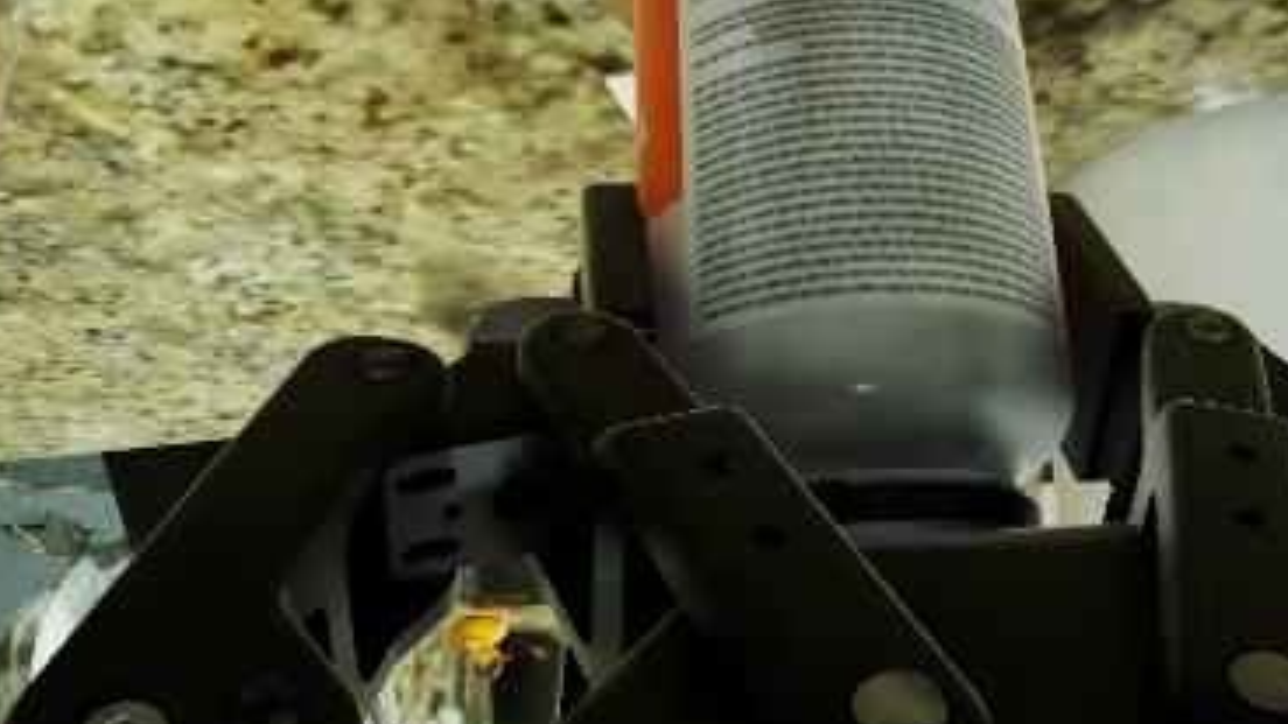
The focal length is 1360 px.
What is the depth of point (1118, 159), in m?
0.373
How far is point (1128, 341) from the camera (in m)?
0.138
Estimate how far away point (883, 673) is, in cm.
8.1
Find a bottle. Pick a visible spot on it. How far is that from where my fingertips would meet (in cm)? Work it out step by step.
Where the fingertips would meet: at (824, 244), depth ≈ 17.7 cm
Bottle: at (880, 29), depth ≈ 14.5 cm
Forward = object depth - fingertip depth = 14.5 - 17.7 = -3.2 cm
Right of the fingertips ≈ 0.2 cm
Down from the fingertips ≈ -2.3 cm
Straight-line distance = √(forward² + right² + down²) = √((-3.2)² + 0.2² + (-2.3)²) = 3.9 cm
